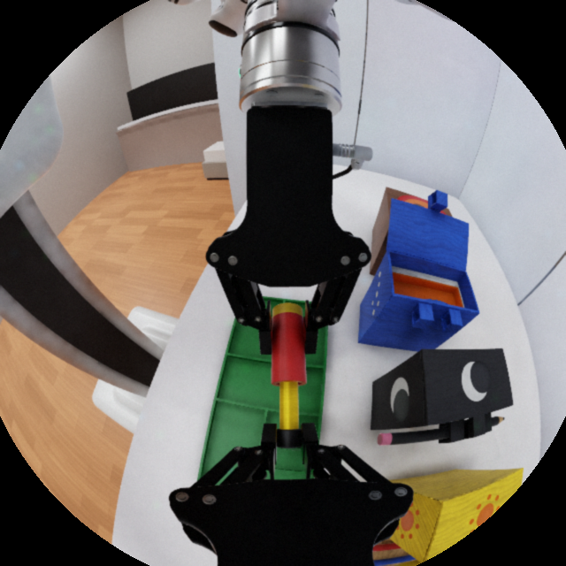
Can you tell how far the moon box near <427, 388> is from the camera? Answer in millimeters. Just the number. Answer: 106
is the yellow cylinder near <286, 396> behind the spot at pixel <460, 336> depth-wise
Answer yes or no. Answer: No.
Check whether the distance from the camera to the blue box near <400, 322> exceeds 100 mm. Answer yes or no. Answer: Yes.
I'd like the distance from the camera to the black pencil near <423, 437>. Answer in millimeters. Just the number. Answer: 93
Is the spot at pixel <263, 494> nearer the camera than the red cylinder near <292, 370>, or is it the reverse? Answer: spot at pixel <263, 494>
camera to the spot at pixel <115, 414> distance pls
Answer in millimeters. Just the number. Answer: 500
